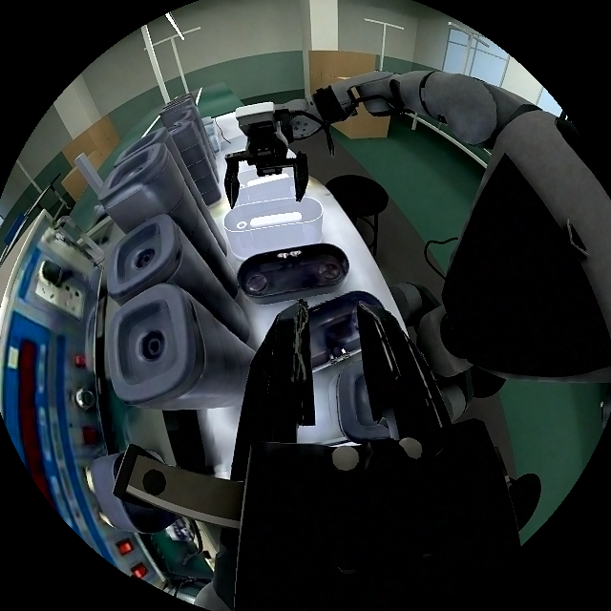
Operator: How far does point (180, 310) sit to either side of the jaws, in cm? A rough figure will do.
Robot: 9 cm left
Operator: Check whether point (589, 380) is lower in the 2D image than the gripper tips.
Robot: Yes
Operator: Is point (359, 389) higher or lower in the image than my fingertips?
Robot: Lower
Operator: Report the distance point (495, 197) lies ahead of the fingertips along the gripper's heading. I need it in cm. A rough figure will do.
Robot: 5 cm
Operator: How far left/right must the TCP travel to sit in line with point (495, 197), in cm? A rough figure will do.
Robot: 13 cm right
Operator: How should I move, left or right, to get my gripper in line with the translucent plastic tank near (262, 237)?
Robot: Left
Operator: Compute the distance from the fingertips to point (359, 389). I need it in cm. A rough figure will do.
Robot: 12 cm
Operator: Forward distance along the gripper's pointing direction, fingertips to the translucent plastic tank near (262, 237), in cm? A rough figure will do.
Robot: 26 cm
